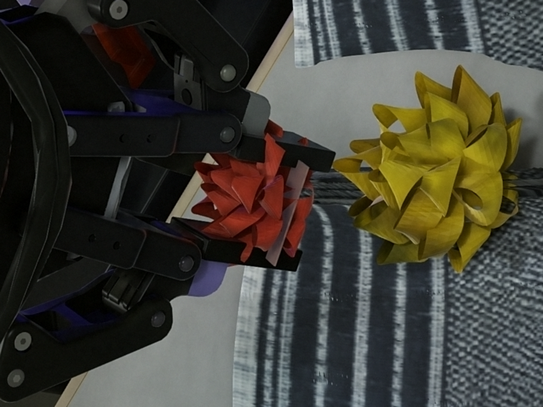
Query: depth of the yellow gift bow seen at (406, 201) relative to the red gift bow seen at (252, 199), how much more
[centimeters] Tell me briefly.
Result: By about 8.6 centimetres.
Query: Verify: the point at (239, 258) has smaller depth from the camera than the point at (378, 158). Reply YES or NO.
Result: YES
Query: depth check: the point at (539, 41) vs the point at (115, 126), which is farther
Tell me briefly.
Result: The point at (539, 41) sits farther back.
Query: What is the distance between the camera and the point at (481, 10)? [centimeters] Tell me briefly.
Result: 68.4 centimetres or so.
